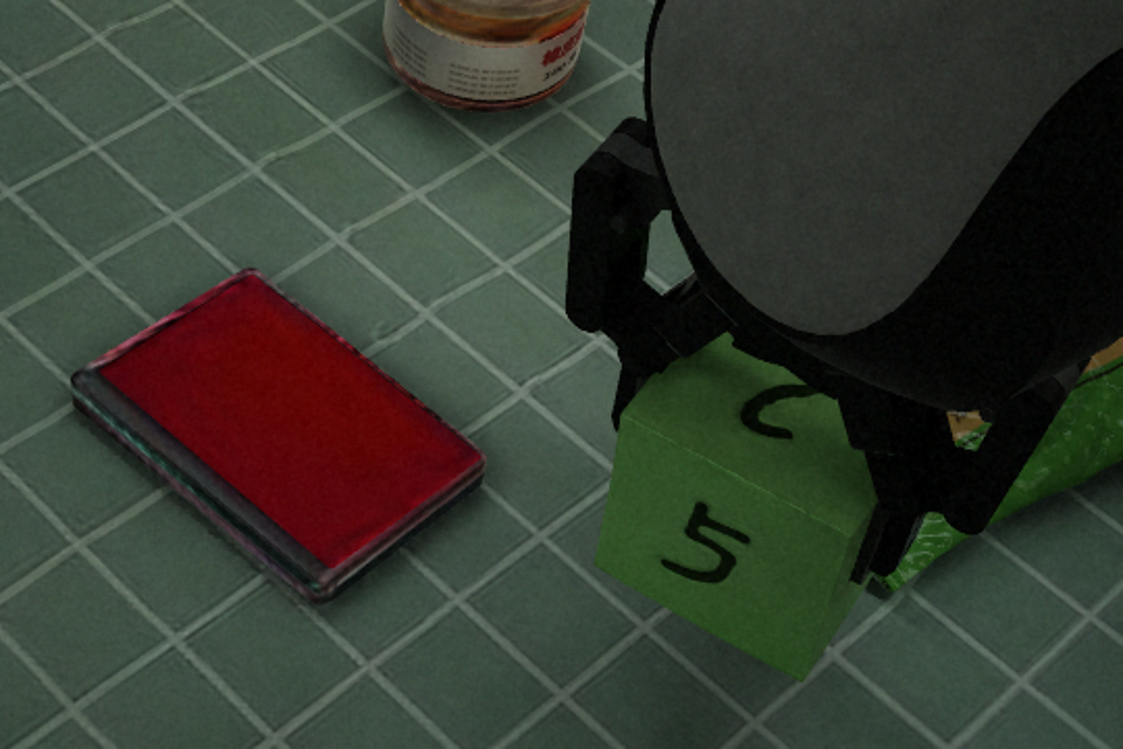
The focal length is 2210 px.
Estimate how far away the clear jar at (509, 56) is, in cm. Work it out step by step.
Physical size ≈ 7.5 cm
Endpoints: (386, 56), (577, 56)
Size in the image = 577 - 386 = 191 px
Depth = focal length · physical size / size in the image = 2210 · 7.5 / 191 = 86.8 cm
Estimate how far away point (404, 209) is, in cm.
82.3
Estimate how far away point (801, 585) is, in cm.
60.8
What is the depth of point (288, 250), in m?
0.80
